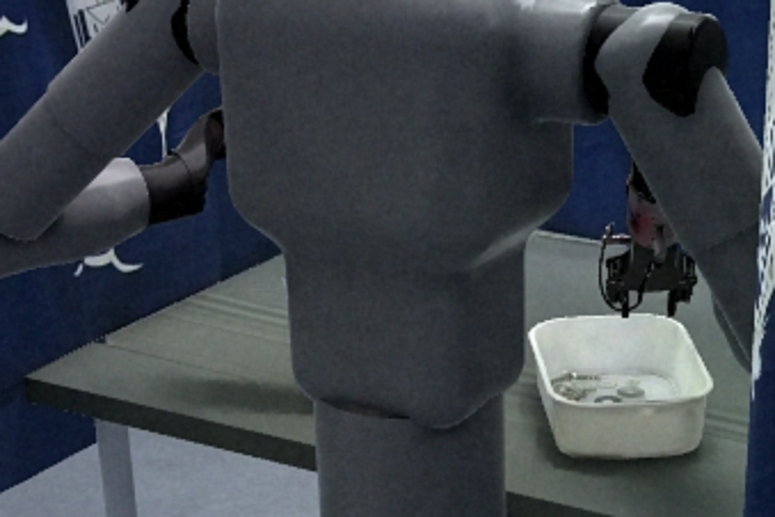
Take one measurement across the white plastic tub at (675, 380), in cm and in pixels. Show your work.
True size ≈ 17.7 cm
Opposite edges: (540, 391), (712, 380)
Size in the image = √((712 - 540)² + (391 - 380)²) = 172 px
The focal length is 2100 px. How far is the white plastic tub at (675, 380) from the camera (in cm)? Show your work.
Depth = focal length · true size / size in the image = 2100 · 17.7 / 172 = 216.1 cm
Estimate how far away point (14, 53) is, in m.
2.168
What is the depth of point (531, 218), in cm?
171.9
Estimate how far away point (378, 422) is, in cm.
178.6
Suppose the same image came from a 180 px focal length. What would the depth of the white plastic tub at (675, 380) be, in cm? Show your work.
Depth = focal length · true size / size in the image = 180 · 17.7 / 172 = 18.5 cm
